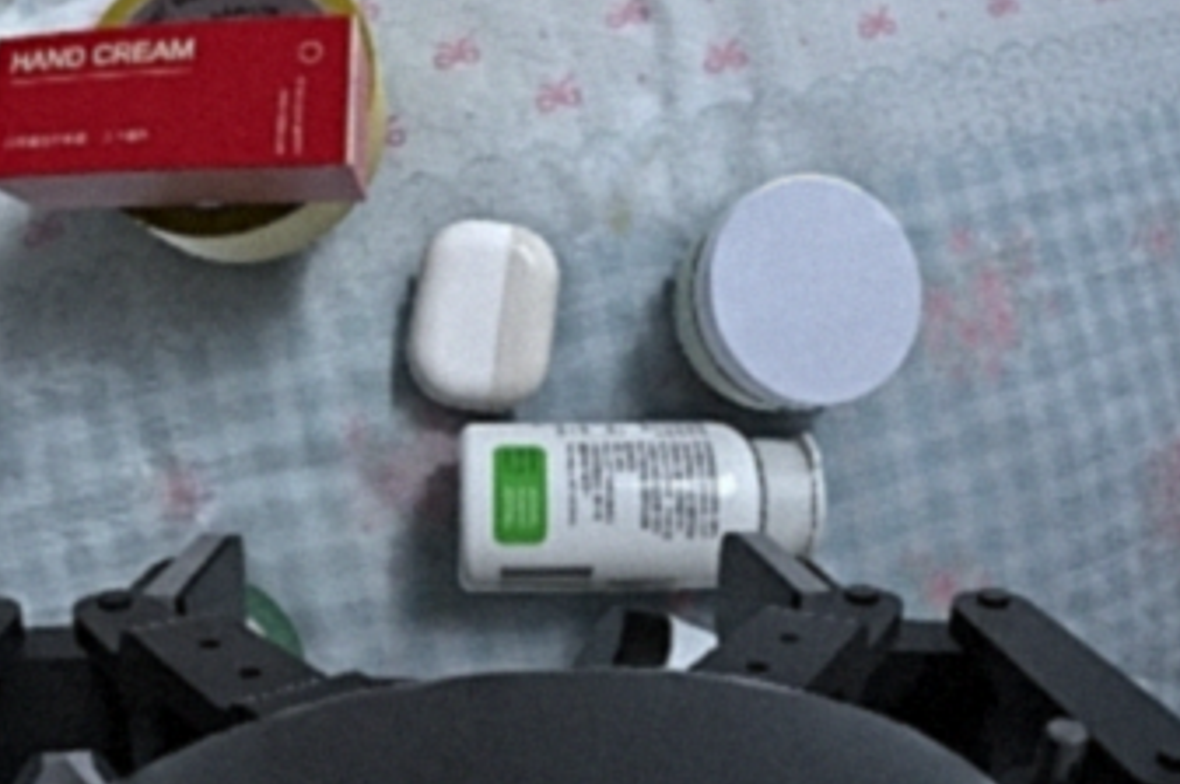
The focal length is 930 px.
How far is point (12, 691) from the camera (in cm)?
10.6
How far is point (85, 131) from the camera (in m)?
0.22
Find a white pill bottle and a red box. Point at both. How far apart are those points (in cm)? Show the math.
White pill bottle: pixel (660, 526), depth: about 24.0 cm
Red box: pixel (190, 103), depth: about 21.8 cm
Difference in the image plane: about 16.1 cm
Depth difference = 24.0 - 21.8 = 2.2 cm
Total distance = sqrt(difference in the image plane^2 + depth difference^2) = sqrt(16.1^2 + 2.2^2) = 16.2 cm
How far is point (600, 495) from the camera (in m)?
0.24
